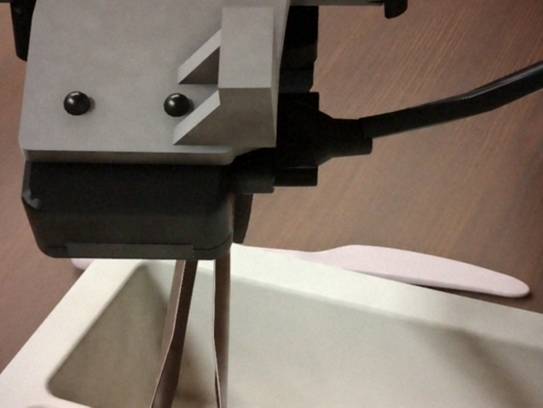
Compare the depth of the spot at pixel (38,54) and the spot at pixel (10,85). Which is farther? the spot at pixel (10,85)
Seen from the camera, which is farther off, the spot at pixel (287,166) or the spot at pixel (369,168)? the spot at pixel (369,168)
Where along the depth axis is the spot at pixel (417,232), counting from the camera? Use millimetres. about 674 mm
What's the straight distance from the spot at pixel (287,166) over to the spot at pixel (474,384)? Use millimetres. about 211 mm
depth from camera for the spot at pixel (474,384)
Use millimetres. about 552 mm
